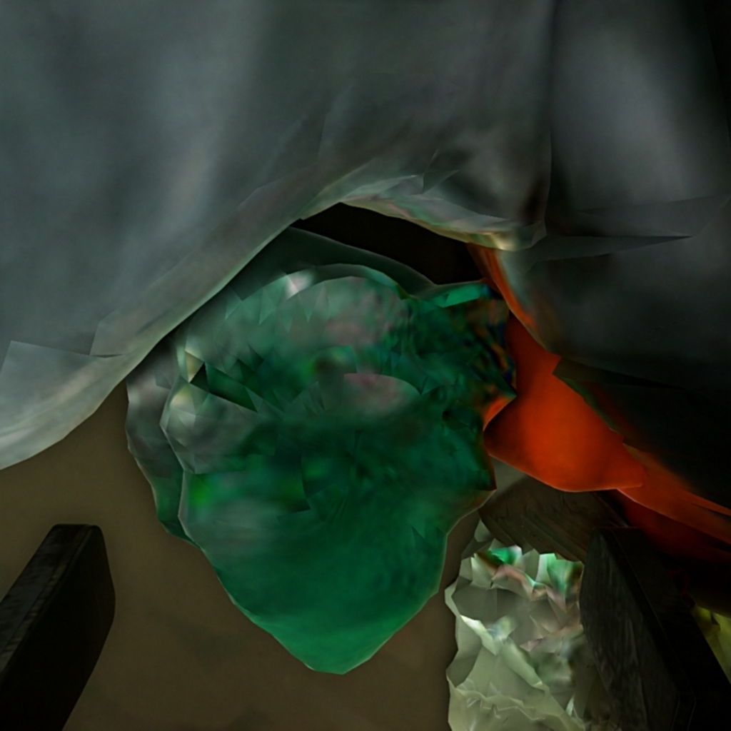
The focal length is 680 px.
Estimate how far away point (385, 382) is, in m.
0.11
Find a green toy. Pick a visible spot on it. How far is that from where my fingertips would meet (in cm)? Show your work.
Where the fingertips would meet: pixel (348, 512), depth ≈ 13.4 cm
Green toy: pixel (358, 400), depth ≈ 10.6 cm
Forward = object depth - fingertip depth = 10.6 - 13.4 = -2.8 cm
Right of the fingertips ≈ 0.2 cm
Down from the fingertips ≈ -2.3 cm
Total distance = √(forward² + right² + down²) = √((-2.8)² + 0.2² + (-2.3)²) = 3.6 cm
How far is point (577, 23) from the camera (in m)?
0.08
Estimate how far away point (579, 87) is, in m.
0.09
